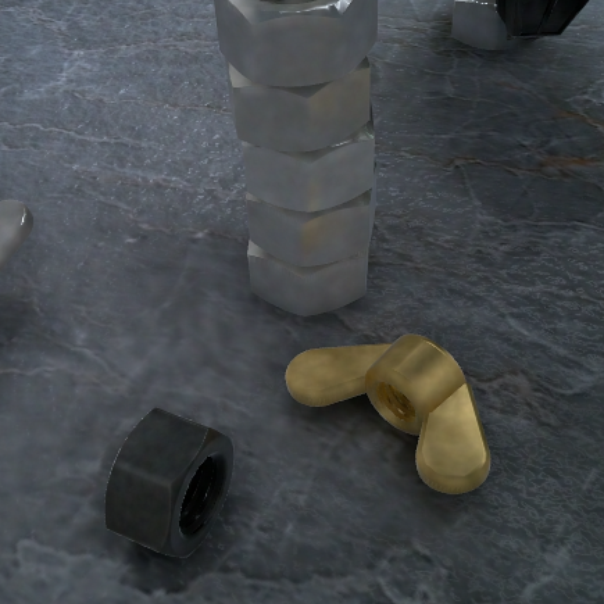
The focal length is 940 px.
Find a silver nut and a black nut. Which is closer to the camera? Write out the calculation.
Silver nut: at (314, 283), depth: about 18.3 cm
Black nut: at (175, 451), depth: about 14.4 cm
Depths: 14.4 < 18.3
Closer: black nut
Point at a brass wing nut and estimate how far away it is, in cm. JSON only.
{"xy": [399, 383], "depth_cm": 15.8}
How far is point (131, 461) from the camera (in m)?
0.143
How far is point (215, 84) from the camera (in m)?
0.257
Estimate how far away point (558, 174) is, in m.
0.215
